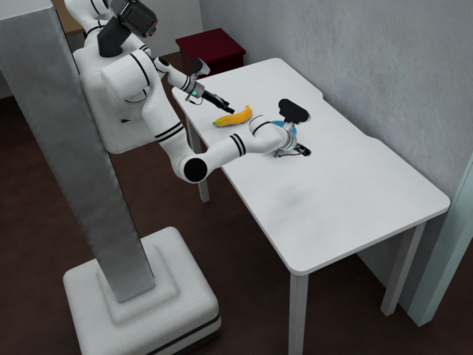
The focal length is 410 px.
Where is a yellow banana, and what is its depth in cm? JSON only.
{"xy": [234, 119], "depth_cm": 172.9}
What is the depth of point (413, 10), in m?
1.263
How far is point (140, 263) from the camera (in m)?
1.547
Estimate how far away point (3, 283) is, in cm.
215.6
